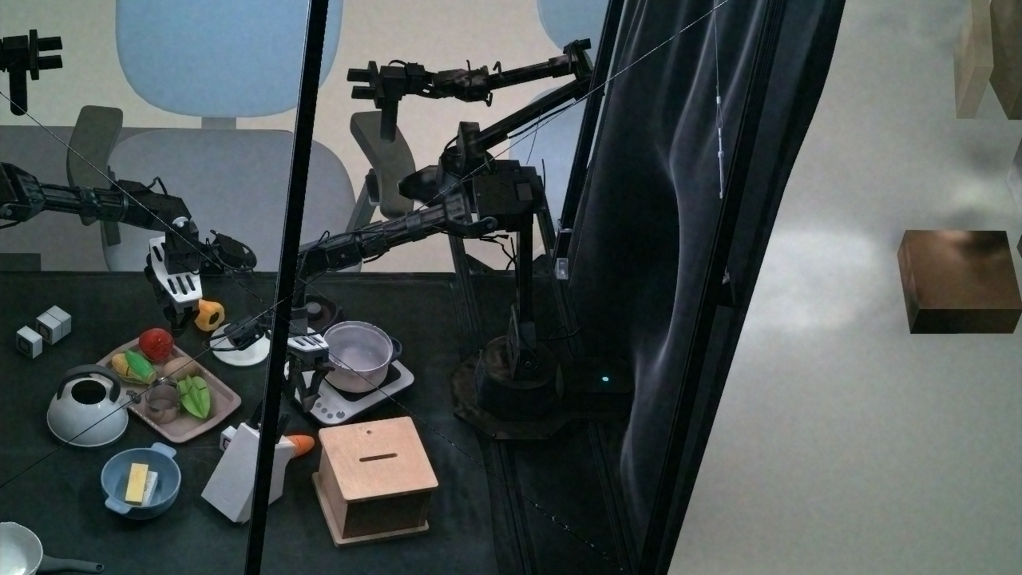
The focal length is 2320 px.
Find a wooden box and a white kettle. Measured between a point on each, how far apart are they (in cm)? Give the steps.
Wooden box: at (375, 495), depth ≈ 346.1 cm
White kettle: at (85, 403), depth ≈ 365.3 cm
Offset in the image plane ≈ 48.4 cm
Depth offset = 365.3 − 346.1 = 19.2 cm
Straight-line distance = √(offset in the image plane² + depth offset²) = √(48.4² + 19.2²) = 52.1 cm
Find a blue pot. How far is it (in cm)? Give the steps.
Location: (114, 491)
Edge pixels: (102, 490), (180, 475)
Span in the image = √((180 − 102)² + (490 − 475)²) = 79 px
Real span ≈ 12.2 cm
Depth = focal length × real span / span in the image = 2320 × 12.2 / 79 = 358.3 cm
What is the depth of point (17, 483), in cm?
351.6
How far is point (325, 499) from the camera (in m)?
3.571
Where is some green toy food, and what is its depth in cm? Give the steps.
Location: (196, 391)
Edge pixels: (186, 377), (205, 417)
Span in the image = √((205 − 186)² + (417 − 377)²) = 44 px
Real span ≈ 7.3 cm
Depth = focal length × real span / span in the image = 2320 × 7.3 / 44 = 384.9 cm
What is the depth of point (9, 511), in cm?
347.3
